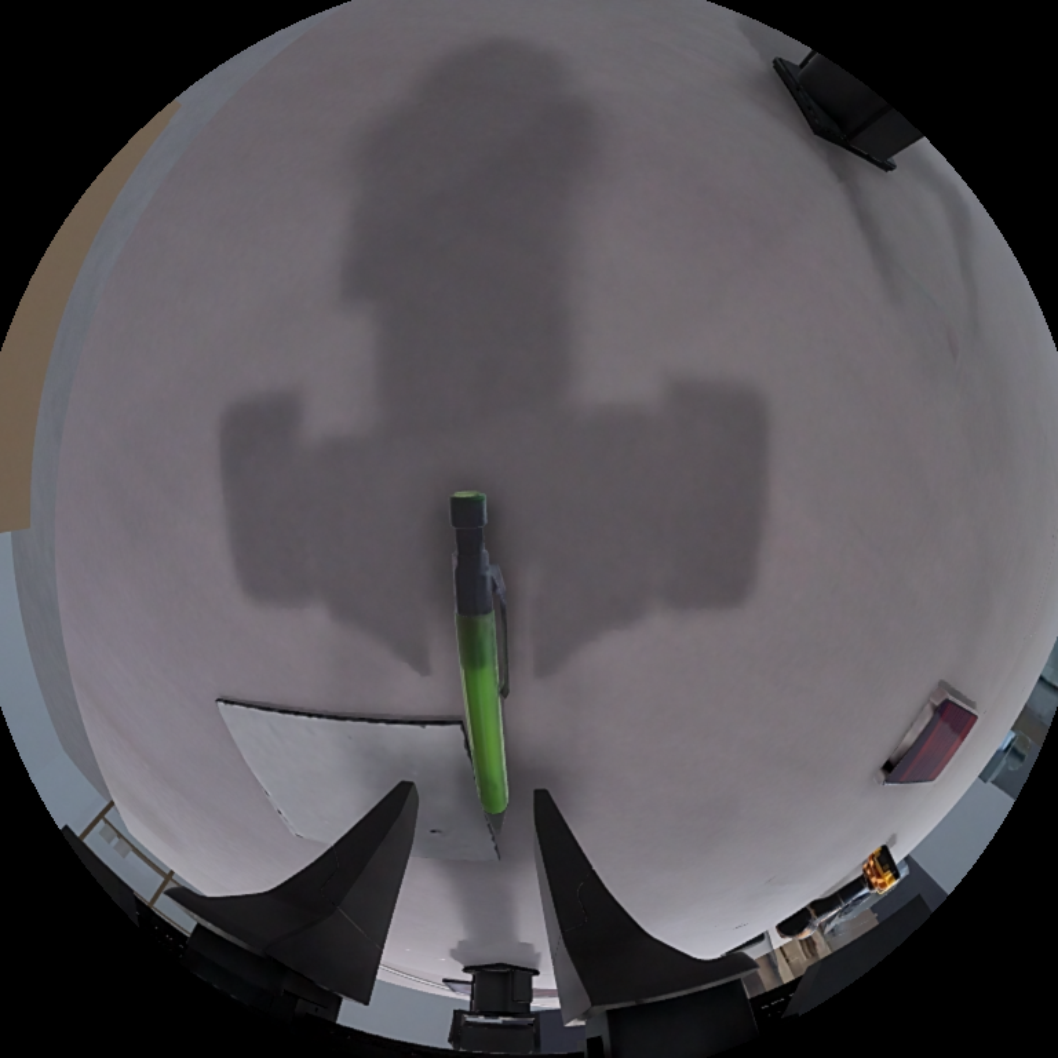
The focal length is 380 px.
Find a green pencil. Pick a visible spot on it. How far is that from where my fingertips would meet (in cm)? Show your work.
Where the fingertips would meet: at (474, 796), depth ≈ 9.7 cm
Green pencil: at (467, 594), depth ≈ 10.8 cm
Forward = object depth − fingertip depth = 10.8 − 9.7 = 1.1 cm
Right of the fingertips ≈ -0.1 cm
Down from the fingertips ≈ -6.3 cm
Straight-line distance = √(forward² + right² + down²) = √(1.1² + (-0.1)² + (-6.3)²) = 6.4 cm
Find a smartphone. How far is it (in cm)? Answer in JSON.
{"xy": [885, 779], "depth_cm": 14.6}
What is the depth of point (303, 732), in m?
0.132
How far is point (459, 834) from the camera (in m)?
0.146
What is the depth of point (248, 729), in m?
0.134
